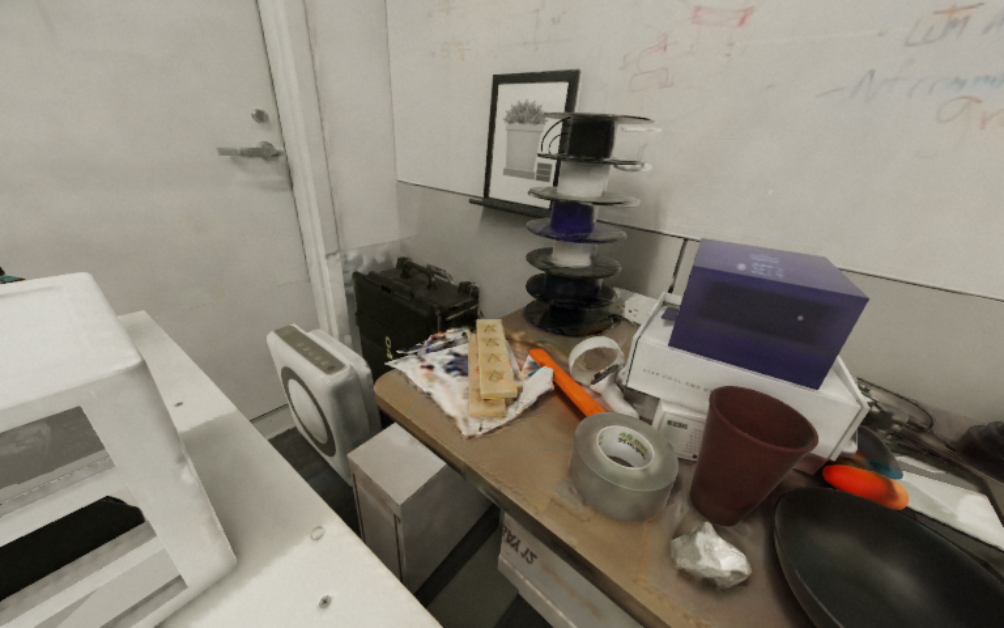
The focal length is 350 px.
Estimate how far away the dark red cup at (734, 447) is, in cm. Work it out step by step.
True span: about 14.2 cm
Edges: (688, 493), (782, 401)
Span in pixels = sqrt((782 - 688)^2 + (493 - 401)^2) = 132 px
Depth = focal length * true span / span in pixels = 350 * 14.2 / 132 = 37.7 cm
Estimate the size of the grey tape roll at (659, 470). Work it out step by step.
True span: about 12.3 cm
Edges: (605, 514), (637, 418)
Span in pixels = sqrt((637 - 605)^2 + (514 - 418)^2) = 101 px
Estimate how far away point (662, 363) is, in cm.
43.9
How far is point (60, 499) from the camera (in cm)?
16.5
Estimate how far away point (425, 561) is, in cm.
91.3
